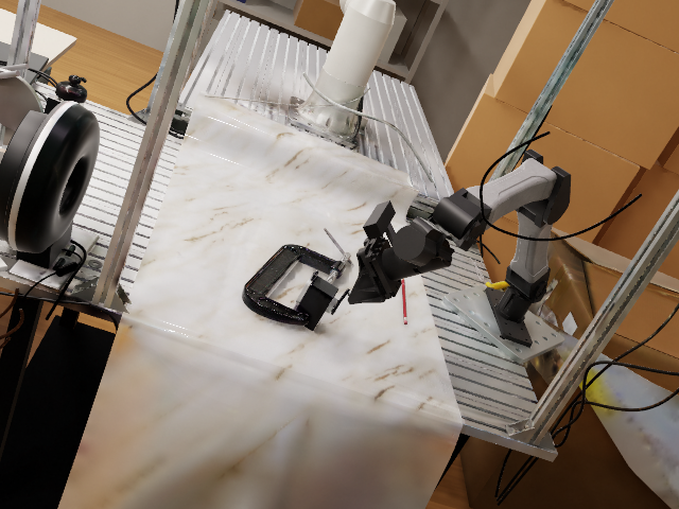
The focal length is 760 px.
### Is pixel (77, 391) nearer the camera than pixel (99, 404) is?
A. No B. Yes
A

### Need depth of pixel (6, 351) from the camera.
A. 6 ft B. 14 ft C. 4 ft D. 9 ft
C

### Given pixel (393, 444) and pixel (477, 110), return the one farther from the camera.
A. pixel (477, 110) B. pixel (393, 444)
A

